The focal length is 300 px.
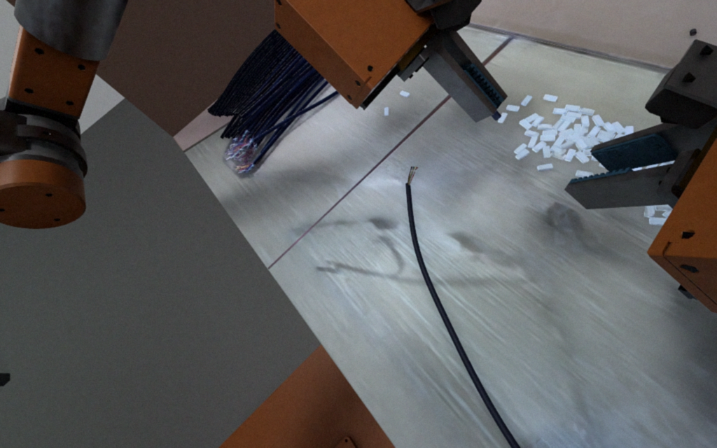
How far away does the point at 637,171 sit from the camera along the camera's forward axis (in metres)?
0.171

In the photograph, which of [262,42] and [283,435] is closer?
[262,42]

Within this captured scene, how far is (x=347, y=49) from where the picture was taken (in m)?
0.206

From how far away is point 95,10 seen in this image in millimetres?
229

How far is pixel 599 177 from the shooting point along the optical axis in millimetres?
193

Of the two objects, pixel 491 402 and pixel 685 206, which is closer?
pixel 685 206

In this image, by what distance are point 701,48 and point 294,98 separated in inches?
17.09

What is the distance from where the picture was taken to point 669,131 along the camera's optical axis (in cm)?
17.4

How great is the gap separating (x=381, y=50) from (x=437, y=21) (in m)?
0.045

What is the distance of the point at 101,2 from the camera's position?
22.7 cm

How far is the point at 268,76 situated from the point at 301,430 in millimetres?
744

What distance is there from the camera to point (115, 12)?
0.789 ft

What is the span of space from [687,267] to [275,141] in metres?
0.425

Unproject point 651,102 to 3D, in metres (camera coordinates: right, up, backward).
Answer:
(0.137, 0.057, -0.141)

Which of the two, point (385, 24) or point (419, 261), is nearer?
point (385, 24)

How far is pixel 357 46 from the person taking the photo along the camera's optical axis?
0.683ft

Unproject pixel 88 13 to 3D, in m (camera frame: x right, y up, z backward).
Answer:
(-0.204, 0.159, -0.228)
